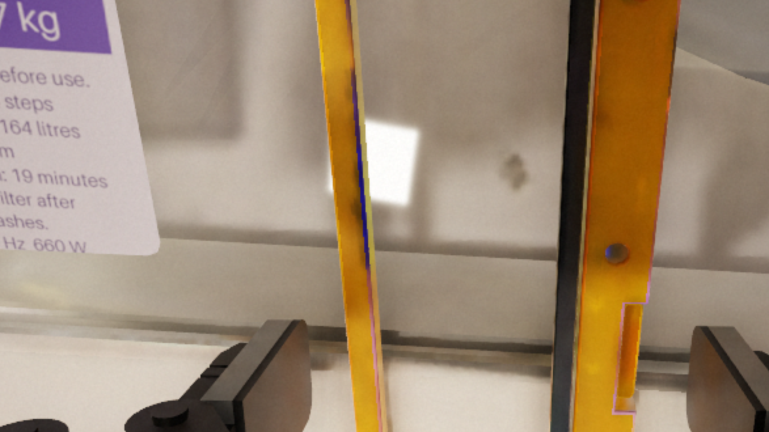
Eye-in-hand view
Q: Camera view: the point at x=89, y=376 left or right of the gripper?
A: left
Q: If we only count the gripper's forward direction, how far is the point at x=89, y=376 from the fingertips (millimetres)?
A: 6
